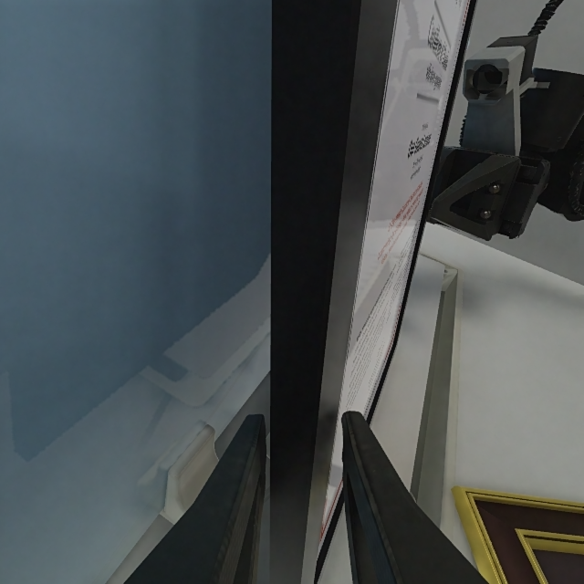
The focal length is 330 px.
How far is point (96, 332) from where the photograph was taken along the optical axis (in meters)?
0.072

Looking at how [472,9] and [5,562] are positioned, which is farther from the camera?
[472,9]

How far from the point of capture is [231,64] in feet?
0.235

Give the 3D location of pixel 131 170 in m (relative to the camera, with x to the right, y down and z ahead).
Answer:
(-0.029, -0.022, 0.061)

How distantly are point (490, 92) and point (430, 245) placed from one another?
0.402 metres

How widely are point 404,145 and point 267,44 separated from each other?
2.09 inches

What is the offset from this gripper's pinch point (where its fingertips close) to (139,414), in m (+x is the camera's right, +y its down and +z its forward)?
(-0.052, 0.000, 0.008)

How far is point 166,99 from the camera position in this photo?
6.1 centimetres

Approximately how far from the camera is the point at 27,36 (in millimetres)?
39

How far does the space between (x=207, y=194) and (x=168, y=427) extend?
0.316 ft

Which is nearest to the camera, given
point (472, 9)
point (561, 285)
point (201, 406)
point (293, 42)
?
point (293, 42)

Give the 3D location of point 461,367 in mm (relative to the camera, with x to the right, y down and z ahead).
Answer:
(184, 82, 363)

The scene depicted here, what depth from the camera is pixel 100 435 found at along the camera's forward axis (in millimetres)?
92

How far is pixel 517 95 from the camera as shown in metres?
0.256

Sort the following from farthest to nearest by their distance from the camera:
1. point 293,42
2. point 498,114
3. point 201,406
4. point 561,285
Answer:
point 561,285 > point 498,114 > point 201,406 > point 293,42

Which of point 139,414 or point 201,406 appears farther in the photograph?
point 201,406

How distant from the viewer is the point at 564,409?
352mm

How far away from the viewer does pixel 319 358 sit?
0.062m

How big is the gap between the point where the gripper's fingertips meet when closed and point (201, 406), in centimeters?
7.7

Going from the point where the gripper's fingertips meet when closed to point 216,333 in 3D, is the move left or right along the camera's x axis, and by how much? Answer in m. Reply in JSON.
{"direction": "left", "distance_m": 0.034}

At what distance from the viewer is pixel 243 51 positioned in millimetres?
73

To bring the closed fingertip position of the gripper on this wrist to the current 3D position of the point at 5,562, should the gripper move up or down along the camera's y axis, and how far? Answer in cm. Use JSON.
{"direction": "down", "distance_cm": 2.5}

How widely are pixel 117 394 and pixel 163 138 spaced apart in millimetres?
67

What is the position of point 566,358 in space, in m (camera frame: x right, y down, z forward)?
(0.358, 0.086, 0.437)

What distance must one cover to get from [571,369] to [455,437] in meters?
0.254

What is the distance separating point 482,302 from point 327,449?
496 mm

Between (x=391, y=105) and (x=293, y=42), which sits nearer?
(x=293, y=42)
